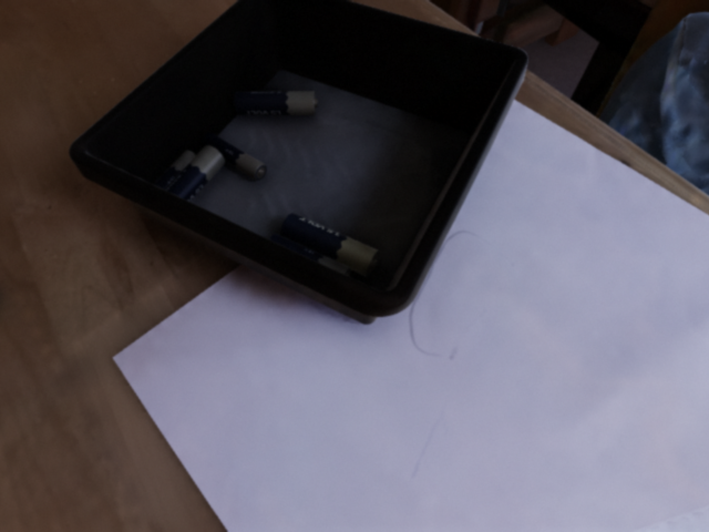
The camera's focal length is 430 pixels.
**Is the point at [383, 432] more distant from the camera than 340 mm?**
nope

**Is the battery seen at [285, 108] farther from the camera than the point at [669, 295], or is it the other way around? Answer in a sentence.**
The battery seen at [285, 108] is the farther one.

**What depth does the camera see the point at [419, 82] at? [millimetres] Tell me briefly.**
Somewhere near 259 mm.

**Relative to the point at [287, 376], how far back does the point at [297, 53] sit? [millimetres] Tell me briefly.**
Roughly 92 mm farther from the camera.

**does the camera sit more than 80 mm from the point at [381, 517]**
yep

**What's the distance to the point at [201, 351] from the camera position? [millimetres] Tell me briefly.**
Maybe 196 mm.

**What is the direct line distance between the battery seen at [285, 108] and the point at [287, 376]? [millimetres] Tell me briefly.**
Just about 163 mm.

